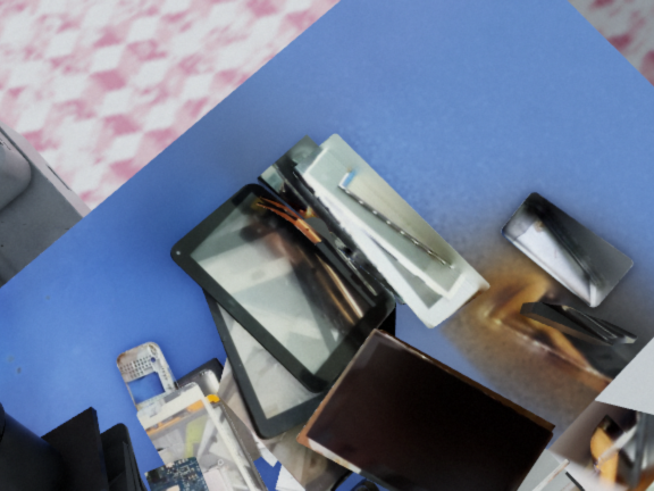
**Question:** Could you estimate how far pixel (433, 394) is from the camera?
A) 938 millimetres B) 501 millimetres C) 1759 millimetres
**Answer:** B

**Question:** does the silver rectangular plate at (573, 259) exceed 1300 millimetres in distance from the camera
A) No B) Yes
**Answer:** A

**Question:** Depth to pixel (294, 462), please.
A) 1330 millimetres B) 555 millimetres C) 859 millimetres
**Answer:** B

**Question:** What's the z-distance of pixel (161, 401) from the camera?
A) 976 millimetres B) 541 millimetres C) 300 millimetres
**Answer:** B

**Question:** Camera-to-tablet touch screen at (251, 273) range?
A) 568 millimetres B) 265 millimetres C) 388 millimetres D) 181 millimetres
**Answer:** A

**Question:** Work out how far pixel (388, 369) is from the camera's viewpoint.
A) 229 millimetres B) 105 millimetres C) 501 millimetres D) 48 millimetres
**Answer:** C

